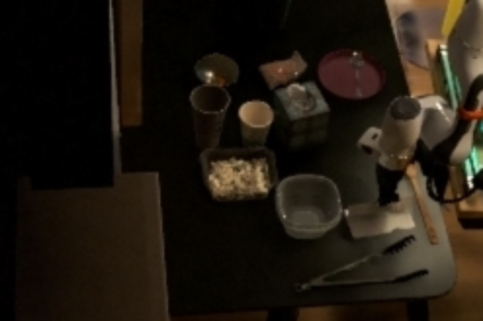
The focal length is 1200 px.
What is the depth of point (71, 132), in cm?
120.0
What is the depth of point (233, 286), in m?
2.85
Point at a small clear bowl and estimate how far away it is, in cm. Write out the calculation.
Location: (219, 65)
Opposite edges: (195, 72), (238, 72)
Apparent span = 238 − 195 = 43 px
Physical span ≈ 11.5 cm
Depth = focal length × physical span / apparent span = 1200 × 11.5 / 43 = 320.9 cm
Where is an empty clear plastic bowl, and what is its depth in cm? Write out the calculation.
Location: (311, 196)
Opposite edges: (276, 206), (342, 206)
Apparent span = 342 − 276 = 66 px
Physical span ≈ 16.6 cm
Depth = focal length × physical span / apparent span = 1200 × 16.6 / 66 = 301.8 cm
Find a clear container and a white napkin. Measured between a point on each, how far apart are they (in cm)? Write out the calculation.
Clear container: at (239, 155), depth ≈ 304.6 cm
White napkin: at (384, 216), depth ≈ 303.8 cm
Gap across the image ≈ 39.7 cm
Depth gap = 304.6 − 303.8 = 0.8 cm
Distance = √(gap across the image² + depth gap²) = √(39.7² + 0.8²) = 39.7 cm
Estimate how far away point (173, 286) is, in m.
2.83
